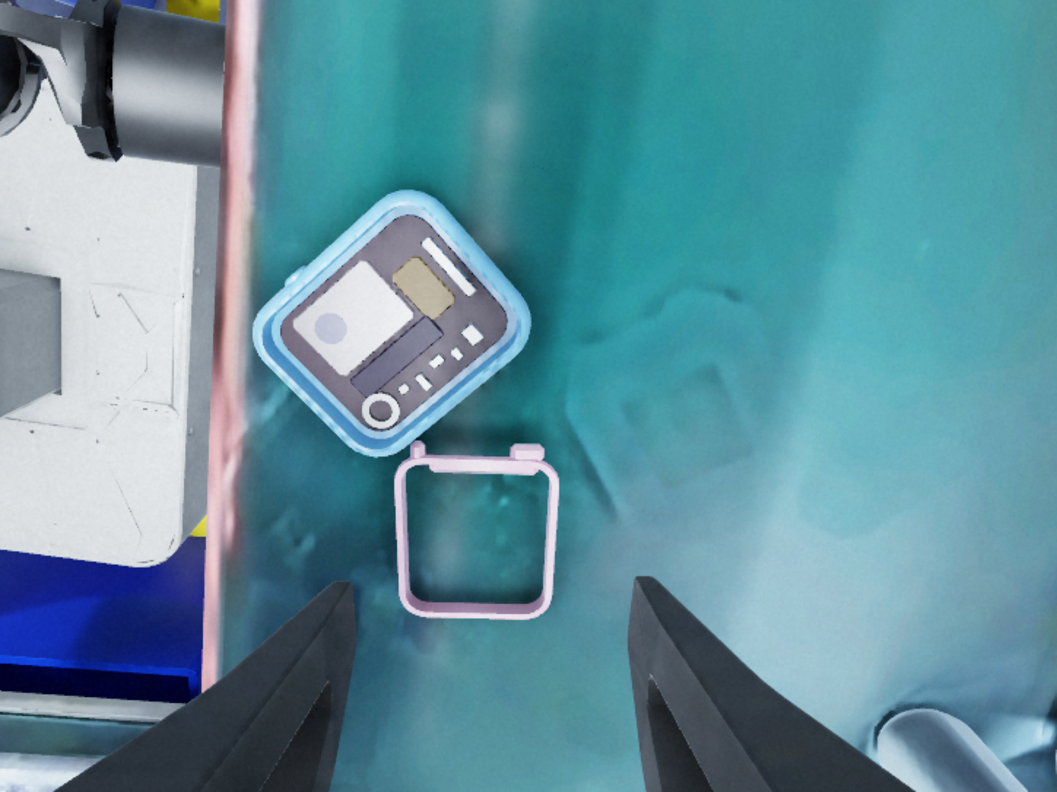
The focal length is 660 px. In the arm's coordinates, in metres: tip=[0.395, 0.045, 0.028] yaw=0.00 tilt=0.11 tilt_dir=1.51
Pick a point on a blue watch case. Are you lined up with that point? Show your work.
Blue watch case: at (346, 336)
Where the gripper would land: (495, 494)
Error right in the picture ≈ -0.030 m
Error up in the picture ≈ 0.038 m
Picture right, in the arm's axes = (cos(yaw), sin(yaw)) = (cos(0.00), sin(0.00)) = (1.000, 0.000)
Picture up, in the arm's axes = (-sin(yaw), cos(yaw)) = (0.000, 1.000)
Move = error right × picture right + error up × picture up = -0.030 × (1.000, 0.000) + 0.038 × (0.000, 1.000) = (-0.030, 0.038) m
Goal = tip + move = (0.395, 0.045) + (-0.030, 0.038) = (0.365, 0.083) m
Length of the move = √((-0.030)² + 0.038²) = 0.048 m
Lined up (within 0.02 m)? 0.048 ≥ 0.02, so no
